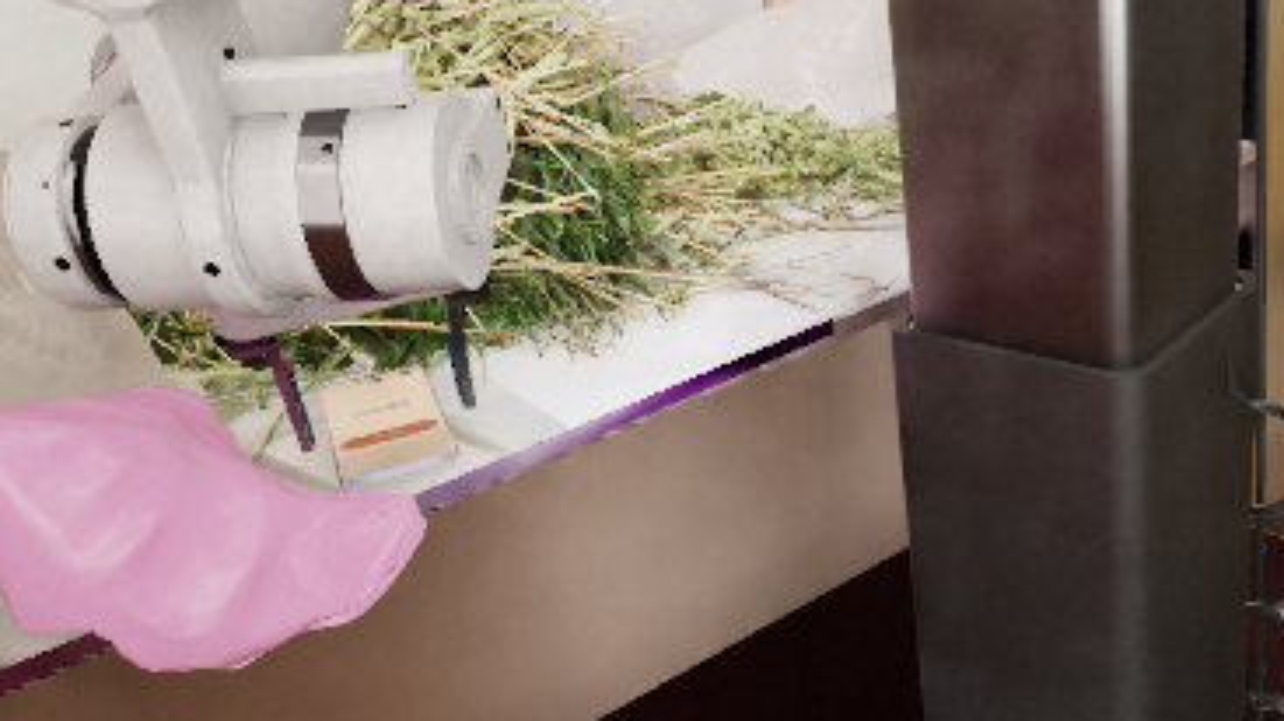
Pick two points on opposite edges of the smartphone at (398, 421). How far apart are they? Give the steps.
Actual size ≈ 7.6 cm
Endpoints: (329, 440), (443, 409)
Apparent size = √((443 − 329)² + (440 − 409)²) = 118 px
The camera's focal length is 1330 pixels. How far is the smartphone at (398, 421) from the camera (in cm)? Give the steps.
Distance = focal length × actual size / apparent size = 1330 × 7.6 / 118 = 85.7 cm
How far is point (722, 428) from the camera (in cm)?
177.5
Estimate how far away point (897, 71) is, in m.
0.594
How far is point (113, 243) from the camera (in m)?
0.415
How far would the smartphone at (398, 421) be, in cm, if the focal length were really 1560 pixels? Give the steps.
Distance = focal length × actual size / apparent size = 1560 × 7.6 / 118 = 100.5 cm
